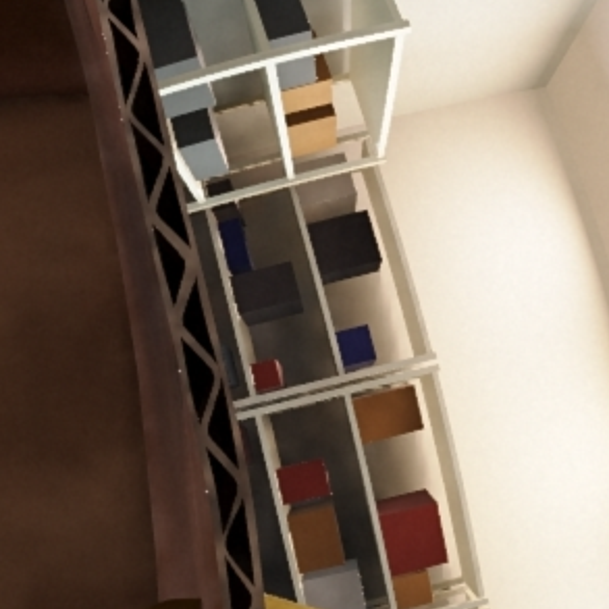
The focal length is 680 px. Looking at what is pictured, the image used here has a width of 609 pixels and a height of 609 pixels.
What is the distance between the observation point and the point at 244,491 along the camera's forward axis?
0.04 meters

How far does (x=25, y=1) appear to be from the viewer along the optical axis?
0.829ft

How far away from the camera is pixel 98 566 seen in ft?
1.14

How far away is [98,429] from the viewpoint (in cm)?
35.3

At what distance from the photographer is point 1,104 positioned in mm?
355

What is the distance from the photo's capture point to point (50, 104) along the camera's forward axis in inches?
14.20

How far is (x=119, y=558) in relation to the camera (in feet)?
1.15

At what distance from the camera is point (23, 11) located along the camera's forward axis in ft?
0.86
